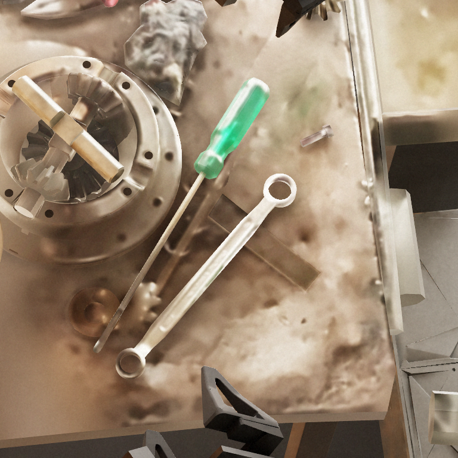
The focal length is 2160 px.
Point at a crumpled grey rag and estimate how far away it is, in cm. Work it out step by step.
Position in the image: (172, 53)
Endpoints: (136, 30), (196, 56)
Span in the image = √((196 − 136)² + (56 − 30)²) = 65 px
True span ≈ 6.3 cm
Depth = focal length × true span ÷ span in the image = 2160 × 6.3 ÷ 65 = 209.4 cm
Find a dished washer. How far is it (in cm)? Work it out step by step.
Position in the image: (79, 322)
Endpoints: (78, 331), (104, 288)
Span in the image = √((104 − 78)² + (331 − 288)²) = 50 px
True span ≈ 4.8 cm
Depth = focal length × true span ÷ span in the image = 2160 × 4.8 ÷ 50 = 207.4 cm
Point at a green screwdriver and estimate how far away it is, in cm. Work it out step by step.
Position in the image: (247, 114)
Endpoints: (93, 349), (261, 81)
Span in the image = √((261 − 93)² + (349 − 81)²) = 316 px
True span ≈ 30.6 cm
Depth = focal length × true span ÷ span in the image = 2160 × 30.6 ÷ 316 = 209.2 cm
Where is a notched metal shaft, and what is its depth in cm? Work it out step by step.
Position in the image: (36, 95)
Endpoints: (16, 80), (119, 177)
Span in the image = √((119 − 16)² + (177 − 80)²) = 141 px
True span ≈ 13.4 cm
Depth = focal length × true span ÷ span in the image = 2160 × 13.4 ÷ 141 = 205.3 cm
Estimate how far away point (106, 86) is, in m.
1.998
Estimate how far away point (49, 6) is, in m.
2.114
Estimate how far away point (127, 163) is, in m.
2.035
